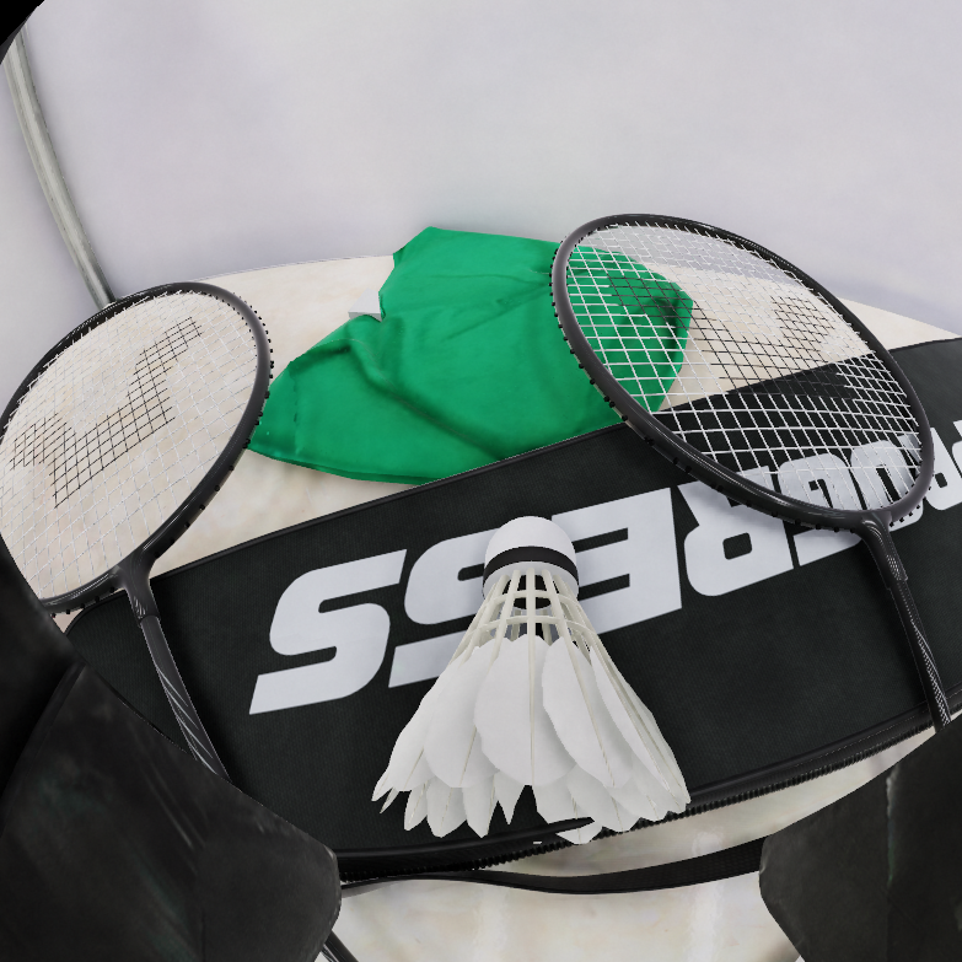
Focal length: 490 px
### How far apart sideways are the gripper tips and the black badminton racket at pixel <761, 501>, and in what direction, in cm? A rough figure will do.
7 cm right

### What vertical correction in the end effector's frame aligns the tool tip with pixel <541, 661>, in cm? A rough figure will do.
3 cm up

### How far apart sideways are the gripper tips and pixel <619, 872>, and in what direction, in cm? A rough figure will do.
2 cm right

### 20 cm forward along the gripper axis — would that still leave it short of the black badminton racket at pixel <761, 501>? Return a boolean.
false

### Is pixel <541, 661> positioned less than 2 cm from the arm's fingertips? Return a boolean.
false

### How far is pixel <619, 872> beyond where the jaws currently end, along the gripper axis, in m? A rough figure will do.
0.06 m

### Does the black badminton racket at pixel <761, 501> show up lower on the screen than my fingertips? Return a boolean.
false

